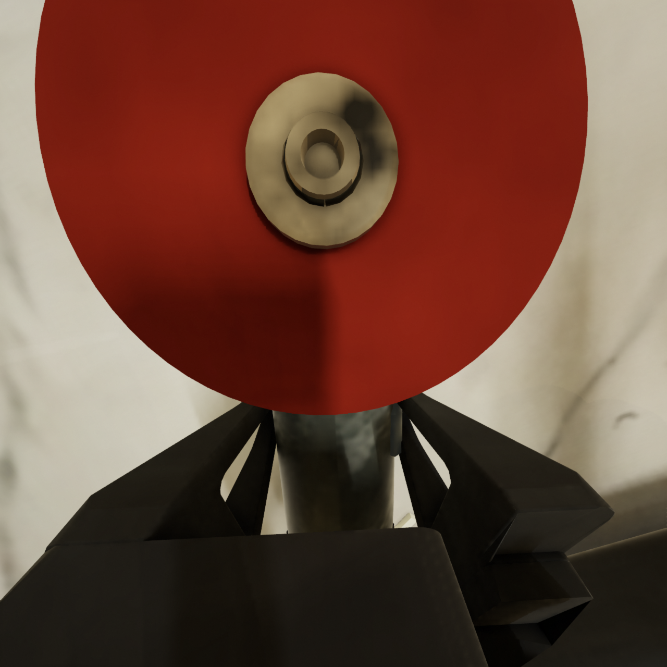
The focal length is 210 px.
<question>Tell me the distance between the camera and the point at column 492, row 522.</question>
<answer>1.7 inches</answer>
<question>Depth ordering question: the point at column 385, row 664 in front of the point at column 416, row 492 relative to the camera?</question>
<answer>yes</answer>
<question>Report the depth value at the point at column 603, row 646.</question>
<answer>5.5 inches</answer>
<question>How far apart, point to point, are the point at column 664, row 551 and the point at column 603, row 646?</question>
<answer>3.7 inches</answer>
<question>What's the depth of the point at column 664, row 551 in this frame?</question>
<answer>6.5 inches</answer>
